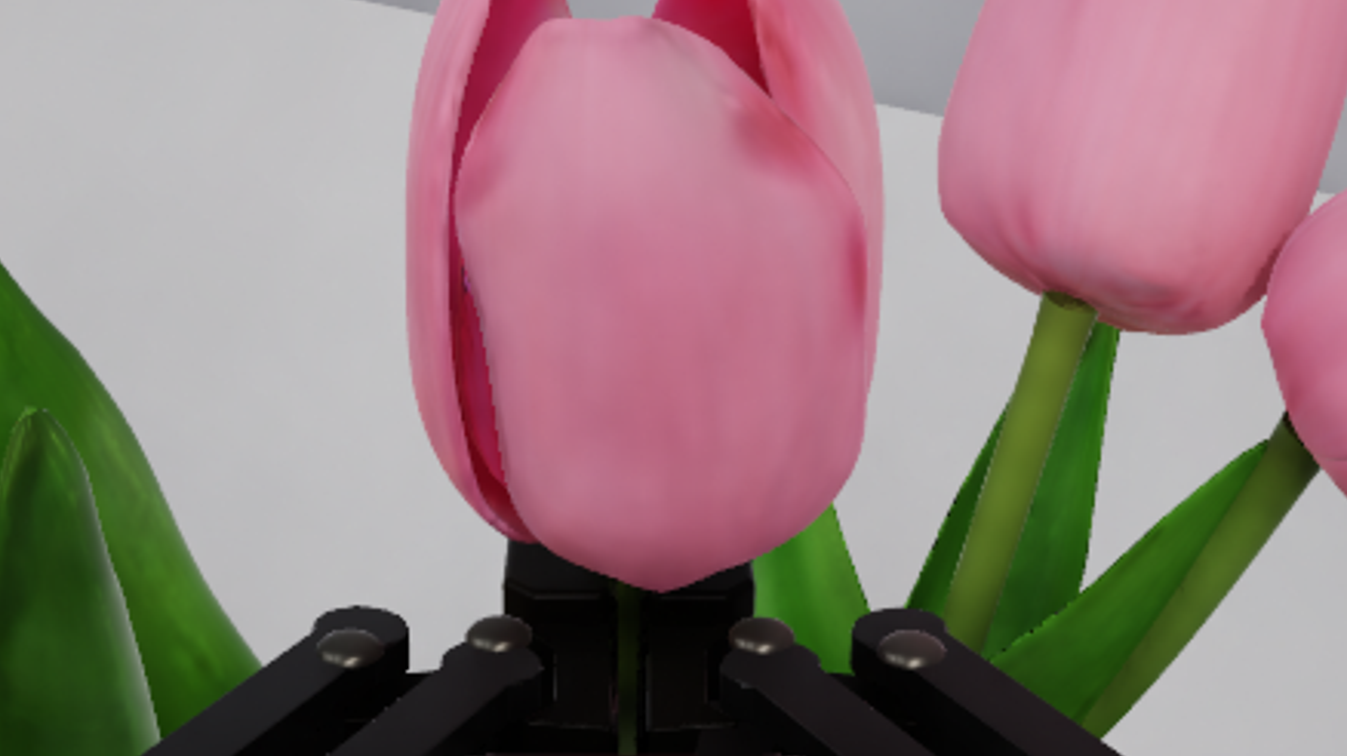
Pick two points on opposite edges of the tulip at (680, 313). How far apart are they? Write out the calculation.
Physical size ~ 2.9 cm
Endpoints: (406, 313), (879, 313)
Apparent size = 879 - 406 = 473 px
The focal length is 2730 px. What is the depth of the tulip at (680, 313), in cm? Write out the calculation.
Distance = focal length * physical size / apparent size = 2730 * 2.9 / 473 = 16.7 cm
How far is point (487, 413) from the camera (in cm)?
17.5
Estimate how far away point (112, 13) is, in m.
0.684
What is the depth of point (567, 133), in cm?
15.4
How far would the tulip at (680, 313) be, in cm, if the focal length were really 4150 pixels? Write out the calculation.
Distance = focal length * physical size / apparent size = 4150 * 2.9 / 473 = 25.4 cm
